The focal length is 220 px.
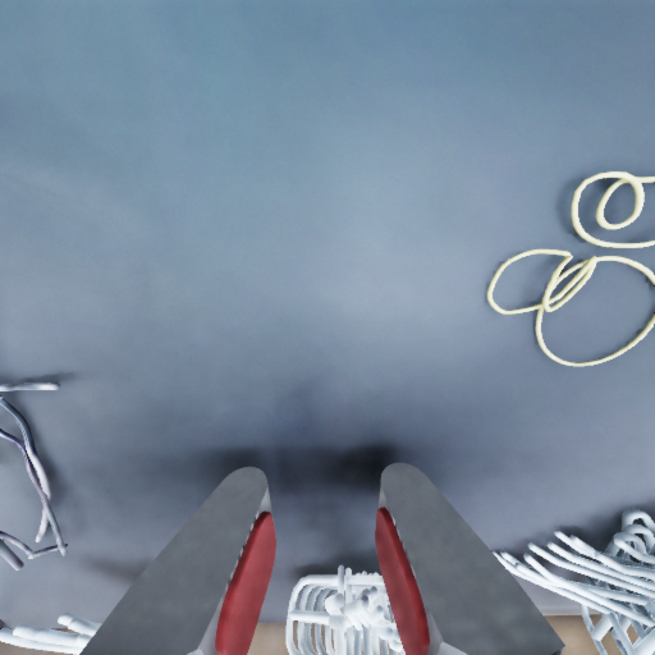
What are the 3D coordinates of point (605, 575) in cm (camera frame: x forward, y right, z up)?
(11.9, 15.0, -13.4)

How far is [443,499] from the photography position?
0.079 meters

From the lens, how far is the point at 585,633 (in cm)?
14.7

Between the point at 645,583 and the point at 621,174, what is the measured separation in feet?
0.658

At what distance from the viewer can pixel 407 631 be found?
0.208 feet

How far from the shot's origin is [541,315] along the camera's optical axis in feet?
0.266

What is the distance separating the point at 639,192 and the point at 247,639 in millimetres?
178

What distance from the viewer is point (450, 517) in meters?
0.073

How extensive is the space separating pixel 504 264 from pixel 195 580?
134 mm

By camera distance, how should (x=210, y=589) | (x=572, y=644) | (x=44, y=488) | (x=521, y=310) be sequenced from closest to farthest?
(x=210, y=589) < (x=521, y=310) < (x=44, y=488) < (x=572, y=644)

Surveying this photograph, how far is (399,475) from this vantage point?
0.087 meters

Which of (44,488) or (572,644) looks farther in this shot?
(572,644)

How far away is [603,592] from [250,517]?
0.193 metres

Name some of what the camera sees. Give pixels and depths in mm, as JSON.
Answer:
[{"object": "cream looped band", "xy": [600, 214], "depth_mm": 68}, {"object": "cream rubber band", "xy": [592, 261], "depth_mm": 73}, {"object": "thin tangled strands", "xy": [40, 486], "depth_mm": 106}, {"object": "bent white rods", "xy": [610, 614], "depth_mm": 117}]

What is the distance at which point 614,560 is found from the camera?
116 mm

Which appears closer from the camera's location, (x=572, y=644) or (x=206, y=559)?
(x=206, y=559)

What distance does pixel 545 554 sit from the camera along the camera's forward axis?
0.123 meters

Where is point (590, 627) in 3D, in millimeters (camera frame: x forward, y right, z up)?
(131, 156, -178)
